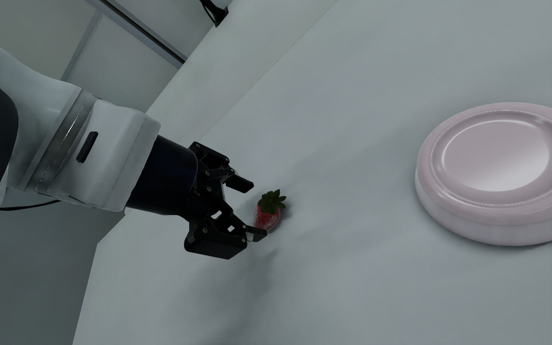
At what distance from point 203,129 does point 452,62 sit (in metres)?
0.551

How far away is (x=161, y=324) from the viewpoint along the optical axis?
1.443 ft

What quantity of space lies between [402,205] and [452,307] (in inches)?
3.71

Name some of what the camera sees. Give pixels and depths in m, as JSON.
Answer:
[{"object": "red strawberry", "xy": [268, 207], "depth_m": 0.327}]

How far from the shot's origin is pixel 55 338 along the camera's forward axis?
0.994 meters

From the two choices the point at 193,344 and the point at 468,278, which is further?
the point at 193,344

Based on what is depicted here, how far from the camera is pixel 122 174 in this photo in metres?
0.139

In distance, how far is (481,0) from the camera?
272 mm

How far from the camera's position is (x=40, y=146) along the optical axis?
145 mm

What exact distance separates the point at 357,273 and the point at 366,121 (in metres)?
0.191

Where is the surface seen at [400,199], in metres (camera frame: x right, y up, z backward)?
(0.134, -0.029, -0.250)

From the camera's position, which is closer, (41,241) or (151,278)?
(151,278)

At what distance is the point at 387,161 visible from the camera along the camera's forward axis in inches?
10.80

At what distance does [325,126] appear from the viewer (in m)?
0.356

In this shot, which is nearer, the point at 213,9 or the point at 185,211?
the point at 185,211

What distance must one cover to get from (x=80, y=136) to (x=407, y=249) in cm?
28.9

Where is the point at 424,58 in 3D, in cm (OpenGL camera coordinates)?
(18.6, 14.3, -29.2)

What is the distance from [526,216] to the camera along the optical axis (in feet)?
0.508
